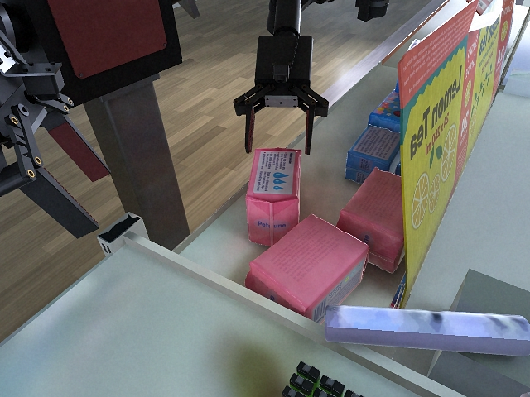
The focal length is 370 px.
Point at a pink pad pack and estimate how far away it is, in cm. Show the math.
Position in the image: (266, 221)
Edge pixels: (246, 196), (299, 197)
Span in the image = √((299 - 246)² + (197 - 196)²) = 53 px
True span ≈ 7.7 cm
Distance = focal length × true span / span in the image = 370 × 7.7 / 53 = 53.8 cm
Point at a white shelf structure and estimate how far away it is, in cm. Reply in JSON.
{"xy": [108, 236], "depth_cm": 52.8}
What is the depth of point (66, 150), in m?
0.388
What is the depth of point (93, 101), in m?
0.890
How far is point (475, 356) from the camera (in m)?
0.364
